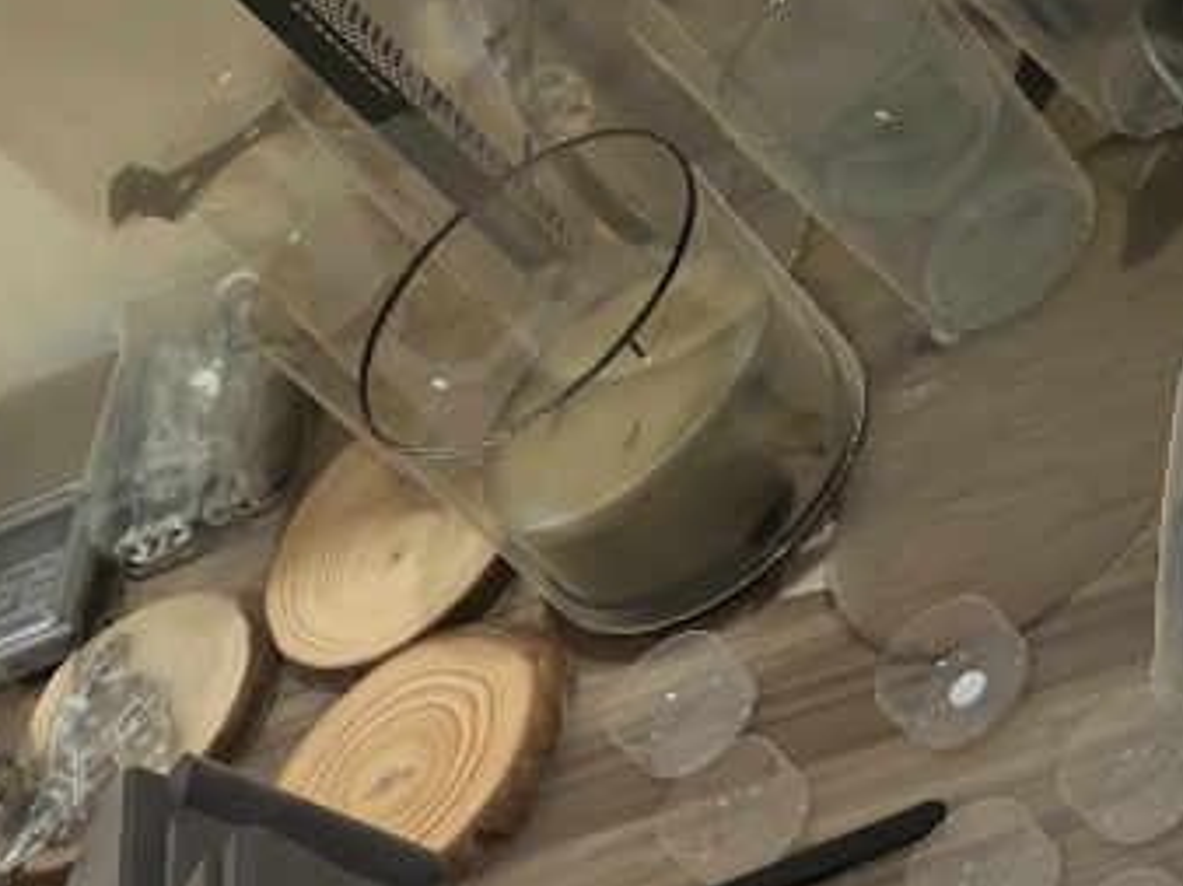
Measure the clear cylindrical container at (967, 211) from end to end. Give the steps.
True size: about 10.2 cm
Opposite edges: (775, 0), (1056, 281)
Size in the image = sqrt((1056 - 775)^2 + (281 - 0)^2) = 397 px
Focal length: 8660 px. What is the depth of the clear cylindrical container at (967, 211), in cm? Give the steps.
Depth = focal length * true size / size in the image = 8660 * 10.2 / 397 = 222.5 cm
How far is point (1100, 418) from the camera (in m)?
2.156
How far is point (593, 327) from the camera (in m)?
2.260
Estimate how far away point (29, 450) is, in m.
2.452
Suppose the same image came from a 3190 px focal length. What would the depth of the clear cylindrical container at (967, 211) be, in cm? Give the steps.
Depth = focal length * true size / size in the image = 3190 * 10.2 / 397 = 82.0 cm
